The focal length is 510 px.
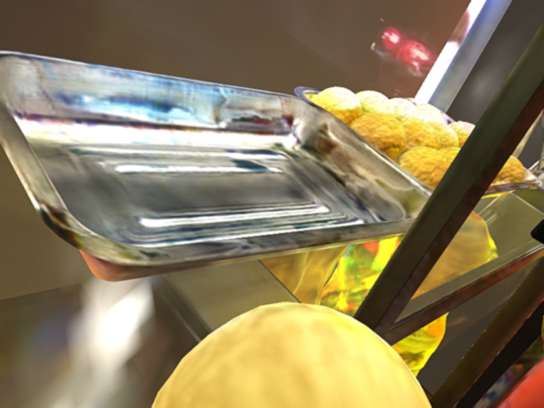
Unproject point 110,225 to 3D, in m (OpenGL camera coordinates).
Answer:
(-0.085, -0.011, -0.268)

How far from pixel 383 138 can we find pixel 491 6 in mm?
317

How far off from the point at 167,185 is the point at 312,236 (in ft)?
0.364

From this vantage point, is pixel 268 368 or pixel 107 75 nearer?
pixel 268 368

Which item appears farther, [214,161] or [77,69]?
[214,161]

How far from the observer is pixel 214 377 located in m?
0.081

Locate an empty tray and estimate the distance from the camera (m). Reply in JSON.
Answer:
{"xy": [179, 173], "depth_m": 0.345}

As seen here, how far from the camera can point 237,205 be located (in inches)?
13.44

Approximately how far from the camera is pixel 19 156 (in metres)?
0.217

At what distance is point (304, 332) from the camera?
0.084 meters

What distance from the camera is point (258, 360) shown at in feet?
0.263

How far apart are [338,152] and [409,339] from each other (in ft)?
1.200

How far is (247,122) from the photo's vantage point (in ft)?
1.414

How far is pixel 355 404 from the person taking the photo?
0.243 feet

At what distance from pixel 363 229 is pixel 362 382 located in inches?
8.73

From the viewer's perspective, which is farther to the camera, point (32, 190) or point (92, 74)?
point (92, 74)

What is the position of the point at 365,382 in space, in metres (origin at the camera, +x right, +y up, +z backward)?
(0.014, -0.027, -0.077)

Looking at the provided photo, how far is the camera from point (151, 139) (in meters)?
0.367
